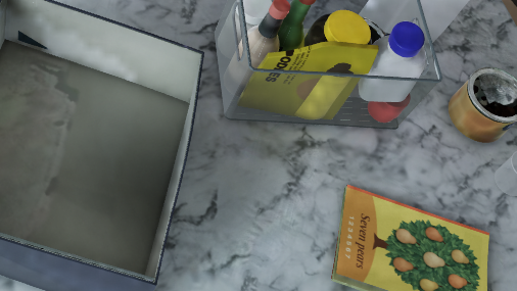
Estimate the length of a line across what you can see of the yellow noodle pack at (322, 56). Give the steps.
Physical size ≈ 13.0 cm
Edge pixels: (267, 53), (374, 59)
Apparent size = √((374 - 267)² + (59 - 53)²) = 107 px
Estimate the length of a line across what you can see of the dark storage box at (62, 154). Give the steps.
Physical size ≈ 33.1 cm
Edge pixels: (19, 281), (110, 19)
Apparent size = √((110 - 19)² + (281 - 19)²) = 277 px
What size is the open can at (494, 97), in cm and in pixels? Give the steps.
Physical size ≈ 10.6 cm
Edge pixels: (460, 132), (515, 77)
Apparent size = √((515 - 460)² + (132 - 77)²) = 78 px
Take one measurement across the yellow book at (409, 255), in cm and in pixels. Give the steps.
Physical size ≈ 19.3 cm
Edge pixels: (338, 232), (487, 282)
Apparent size = √((487 - 338)² + (282 - 232)²) = 157 px
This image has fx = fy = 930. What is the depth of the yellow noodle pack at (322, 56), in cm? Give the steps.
Depth = focal length × physical size / apparent size = 930 × 13.0 / 107 = 113.0 cm
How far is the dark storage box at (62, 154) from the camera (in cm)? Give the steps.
Depth = focal length × physical size / apparent size = 930 × 33.1 / 277 = 111.1 cm
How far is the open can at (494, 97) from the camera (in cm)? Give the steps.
Depth = focal length × physical size / apparent size = 930 × 10.6 / 78 = 126.4 cm
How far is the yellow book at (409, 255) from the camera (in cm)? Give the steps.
Depth = focal length × physical size / apparent size = 930 × 19.3 / 157 = 114.3 cm
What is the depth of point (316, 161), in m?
1.206
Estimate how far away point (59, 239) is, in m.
1.076
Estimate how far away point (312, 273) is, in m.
1.116
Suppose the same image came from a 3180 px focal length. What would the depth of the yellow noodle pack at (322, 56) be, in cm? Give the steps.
Depth = focal length × physical size / apparent size = 3180 × 13.0 / 107 = 386.4 cm
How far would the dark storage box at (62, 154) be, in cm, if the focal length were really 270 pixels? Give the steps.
Depth = focal length × physical size / apparent size = 270 × 33.1 / 277 = 32.3 cm
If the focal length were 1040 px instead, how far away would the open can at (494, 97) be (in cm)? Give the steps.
Depth = focal length × physical size / apparent size = 1040 × 10.6 / 78 = 141.3 cm
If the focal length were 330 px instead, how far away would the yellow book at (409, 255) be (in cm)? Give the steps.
Depth = focal length × physical size / apparent size = 330 × 19.3 / 157 = 40.6 cm
